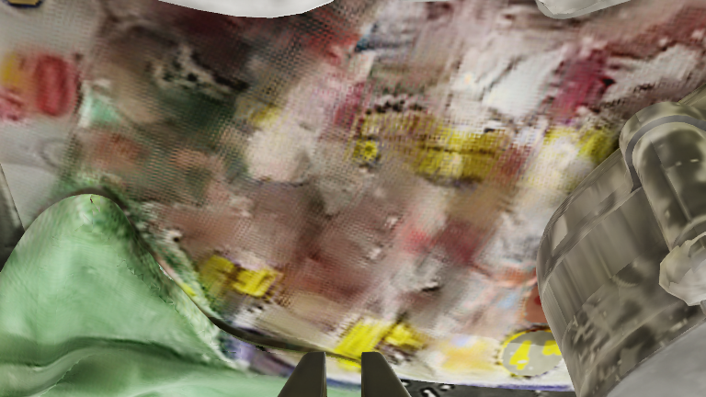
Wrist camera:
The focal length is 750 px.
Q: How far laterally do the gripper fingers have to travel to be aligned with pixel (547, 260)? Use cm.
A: 5.4 cm right
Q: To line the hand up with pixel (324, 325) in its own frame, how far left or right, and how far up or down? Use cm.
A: 0.5 cm left / 6.6 cm down
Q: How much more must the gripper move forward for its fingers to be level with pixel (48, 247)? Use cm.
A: 8.5 cm
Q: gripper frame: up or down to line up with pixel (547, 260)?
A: Down
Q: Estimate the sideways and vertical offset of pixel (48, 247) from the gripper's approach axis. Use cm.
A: 8.0 cm left / 2.8 cm down
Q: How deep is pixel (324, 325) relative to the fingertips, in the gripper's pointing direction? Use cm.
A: 9.7 cm
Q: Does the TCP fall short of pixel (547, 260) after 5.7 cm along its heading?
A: Yes
